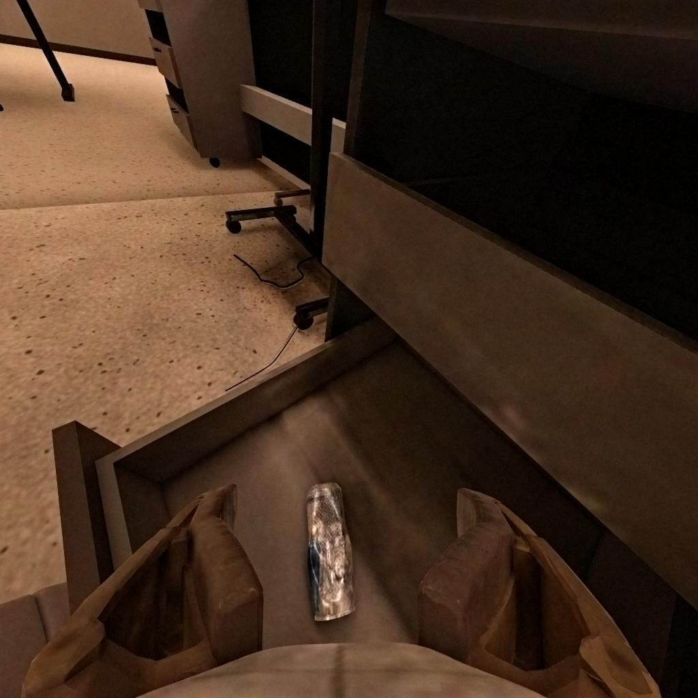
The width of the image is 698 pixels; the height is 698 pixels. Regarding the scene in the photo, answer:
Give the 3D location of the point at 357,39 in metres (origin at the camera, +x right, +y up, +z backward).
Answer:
(0.007, 0.253, -0.199)

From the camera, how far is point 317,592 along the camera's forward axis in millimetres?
283

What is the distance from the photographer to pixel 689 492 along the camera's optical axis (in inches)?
5.38

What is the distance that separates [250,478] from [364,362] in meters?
0.31

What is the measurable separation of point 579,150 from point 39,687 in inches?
33.37

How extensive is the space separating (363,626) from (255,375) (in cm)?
53.8

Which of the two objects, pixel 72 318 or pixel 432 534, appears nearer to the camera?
pixel 432 534

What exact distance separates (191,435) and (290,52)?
173.8cm

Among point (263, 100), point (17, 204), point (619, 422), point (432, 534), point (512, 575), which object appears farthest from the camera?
point (263, 100)

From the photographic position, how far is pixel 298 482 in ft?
1.27

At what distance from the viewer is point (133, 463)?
0.955ft

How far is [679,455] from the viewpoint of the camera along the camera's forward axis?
0.13 m

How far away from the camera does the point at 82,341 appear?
0.67 meters

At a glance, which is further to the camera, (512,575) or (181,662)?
(512,575)

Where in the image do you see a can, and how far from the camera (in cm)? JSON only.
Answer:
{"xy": [330, 518], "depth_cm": 32.4}

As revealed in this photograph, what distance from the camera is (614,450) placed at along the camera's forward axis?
0.514 ft

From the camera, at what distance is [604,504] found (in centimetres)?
17.5

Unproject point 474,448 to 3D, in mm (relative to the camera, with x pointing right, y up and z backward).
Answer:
(241, -191, -466)
